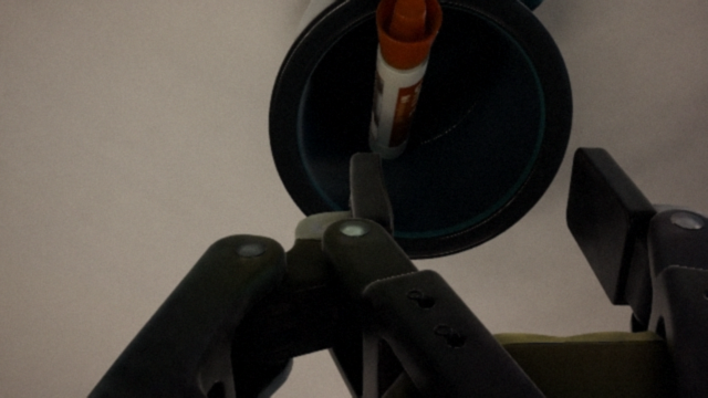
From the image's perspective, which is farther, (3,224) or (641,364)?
(3,224)

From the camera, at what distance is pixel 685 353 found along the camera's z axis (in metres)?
0.09

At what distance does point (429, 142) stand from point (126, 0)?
0.489ft

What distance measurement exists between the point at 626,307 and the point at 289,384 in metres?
0.20

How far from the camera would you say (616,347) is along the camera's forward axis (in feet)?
0.32

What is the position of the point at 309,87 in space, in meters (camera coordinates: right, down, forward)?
(-0.019, -0.047, 0.288)

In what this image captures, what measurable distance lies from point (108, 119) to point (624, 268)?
25.7 centimetres

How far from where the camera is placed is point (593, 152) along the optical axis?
0.531 ft

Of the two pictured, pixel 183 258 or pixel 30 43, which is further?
pixel 183 258

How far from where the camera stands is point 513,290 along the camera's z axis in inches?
14.73

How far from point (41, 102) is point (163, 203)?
0.07 metres

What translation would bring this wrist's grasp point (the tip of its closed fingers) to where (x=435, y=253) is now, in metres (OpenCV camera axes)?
(0.000, 0.025, 0.080)

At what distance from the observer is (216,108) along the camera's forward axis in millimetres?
322

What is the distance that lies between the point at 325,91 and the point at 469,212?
9.2 cm

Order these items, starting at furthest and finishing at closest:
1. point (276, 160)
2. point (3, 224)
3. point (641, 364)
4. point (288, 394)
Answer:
point (288, 394) → point (3, 224) → point (276, 160) → point (641, 364)

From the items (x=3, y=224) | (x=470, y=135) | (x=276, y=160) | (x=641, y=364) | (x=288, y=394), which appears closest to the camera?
(x=641, y=364)

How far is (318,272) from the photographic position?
12.3cm

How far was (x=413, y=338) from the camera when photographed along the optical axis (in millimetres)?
92

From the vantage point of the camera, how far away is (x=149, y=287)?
367mm

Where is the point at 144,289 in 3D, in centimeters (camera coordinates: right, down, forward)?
(-11.3, 4.9, 36.7)

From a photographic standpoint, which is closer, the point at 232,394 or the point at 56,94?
the point at 232,394

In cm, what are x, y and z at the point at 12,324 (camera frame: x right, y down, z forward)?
(-18.8, 6.9, 37.5)

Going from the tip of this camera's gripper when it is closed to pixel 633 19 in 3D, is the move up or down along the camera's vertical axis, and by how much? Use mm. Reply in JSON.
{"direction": "up", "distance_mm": 77}

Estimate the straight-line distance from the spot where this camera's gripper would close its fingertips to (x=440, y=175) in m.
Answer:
0.12

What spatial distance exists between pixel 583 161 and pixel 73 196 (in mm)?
265

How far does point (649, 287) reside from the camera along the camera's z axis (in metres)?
0.13

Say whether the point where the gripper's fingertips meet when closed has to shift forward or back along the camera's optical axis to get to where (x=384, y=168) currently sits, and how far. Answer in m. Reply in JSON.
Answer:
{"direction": "forward", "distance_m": 0.127}
